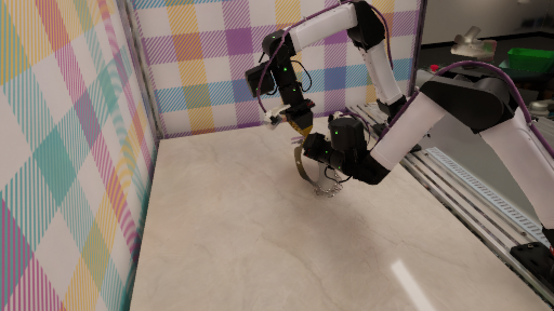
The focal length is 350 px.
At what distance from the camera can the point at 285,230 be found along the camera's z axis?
30.71 inches

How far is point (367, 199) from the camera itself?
86.2cm

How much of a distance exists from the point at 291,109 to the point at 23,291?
66.0cm

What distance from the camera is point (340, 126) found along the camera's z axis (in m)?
0.74

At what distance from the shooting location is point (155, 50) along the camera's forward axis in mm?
1152

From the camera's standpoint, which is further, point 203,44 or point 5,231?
point 203,44

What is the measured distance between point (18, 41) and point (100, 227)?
0.32 m

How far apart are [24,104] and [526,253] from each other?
2.859 feet

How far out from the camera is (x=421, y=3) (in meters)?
1.27

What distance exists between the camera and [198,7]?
3.666 ft

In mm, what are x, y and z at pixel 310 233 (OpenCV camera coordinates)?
(73, 173, 766)

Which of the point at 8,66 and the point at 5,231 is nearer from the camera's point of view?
the point at 5,231

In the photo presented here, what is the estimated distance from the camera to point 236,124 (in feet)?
4.40

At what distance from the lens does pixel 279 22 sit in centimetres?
119.3

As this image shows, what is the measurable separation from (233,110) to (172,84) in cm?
23.5

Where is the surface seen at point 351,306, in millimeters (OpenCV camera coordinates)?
(129, 262, 603)

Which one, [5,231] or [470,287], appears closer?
[5,231]

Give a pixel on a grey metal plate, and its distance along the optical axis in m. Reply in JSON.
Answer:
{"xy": [322, 185], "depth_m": 0.898}
